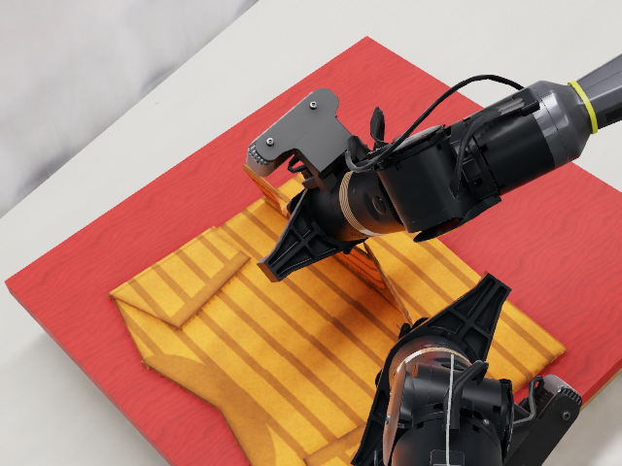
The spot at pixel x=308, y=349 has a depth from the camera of 90.1 cm.
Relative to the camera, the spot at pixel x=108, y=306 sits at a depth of 95.6 cm.
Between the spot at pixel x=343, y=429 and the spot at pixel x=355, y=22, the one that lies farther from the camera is the spot at pixel x=355, y=22.
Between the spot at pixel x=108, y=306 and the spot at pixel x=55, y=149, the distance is 31.6 cm.
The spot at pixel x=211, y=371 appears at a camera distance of 89.5 cm.
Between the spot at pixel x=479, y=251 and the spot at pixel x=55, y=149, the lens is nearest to the spot at pixel x=479, y=251.
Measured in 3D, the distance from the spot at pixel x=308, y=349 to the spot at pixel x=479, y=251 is 18.7 cm.
